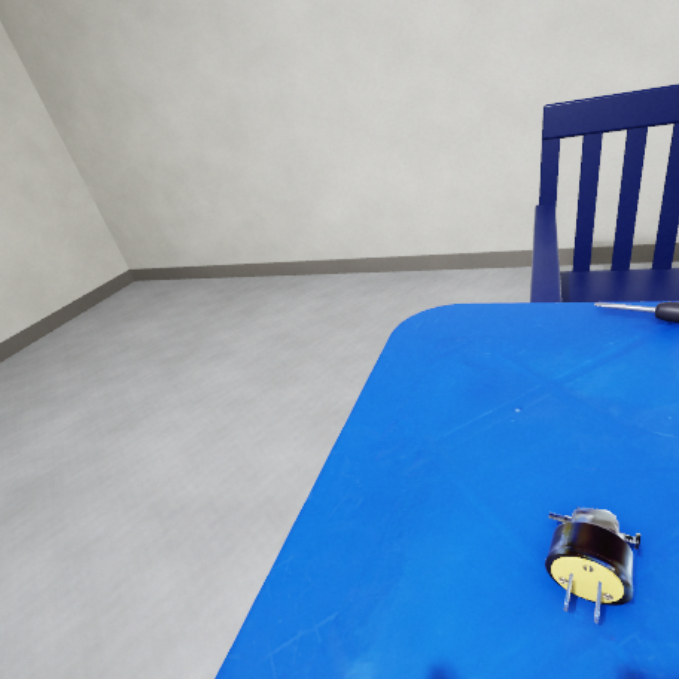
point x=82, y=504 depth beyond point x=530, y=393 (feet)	3.6
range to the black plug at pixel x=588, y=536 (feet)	0.6
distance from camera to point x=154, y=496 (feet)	4.5
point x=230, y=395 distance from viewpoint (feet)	5.9
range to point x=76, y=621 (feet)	3.5
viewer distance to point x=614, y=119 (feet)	3.3
